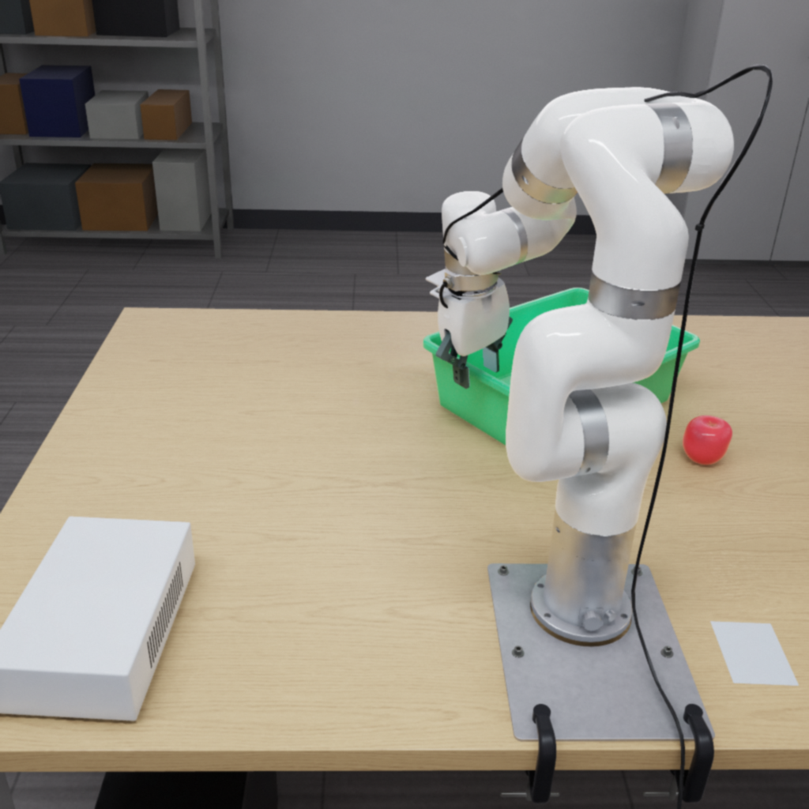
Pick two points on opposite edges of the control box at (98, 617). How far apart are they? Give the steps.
Physical size: about 18.2 cm
Endpoints: (10, 613), (173, 622)
Apparent size = sqrt((173 - 10)^2 + (622 - 613)^2) = 163 px
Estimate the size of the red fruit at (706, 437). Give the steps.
Physical size: about 8.0 cm
Endpoints: (698, 463), (714, 416)
Apparent size = sqrt((714 - 698)^2 + (463 - 416)^2) = 50 px
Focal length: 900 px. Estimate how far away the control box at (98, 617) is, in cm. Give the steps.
Distance from the camera = focal length * physical size / apparent size = 900 * 18.2 / 163 = 100.5 cm
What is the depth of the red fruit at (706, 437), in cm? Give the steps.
Distance from the camera = focal length * physical size / apparent size = 900 * 8.0 / 50 = 144.0 cm
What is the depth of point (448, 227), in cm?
125.9
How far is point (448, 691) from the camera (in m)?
1.030
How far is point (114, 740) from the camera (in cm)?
96.0
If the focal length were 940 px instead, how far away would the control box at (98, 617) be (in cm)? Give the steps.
Distance from the camera = focal length * physical size / apparent size = 940 * 18.2 / 163 = 105.0 cm
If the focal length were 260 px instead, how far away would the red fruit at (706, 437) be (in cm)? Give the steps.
Distance from the camera = focal length * physical size / apparent size = 260 * 8.0 / 50 = 41.6 cm
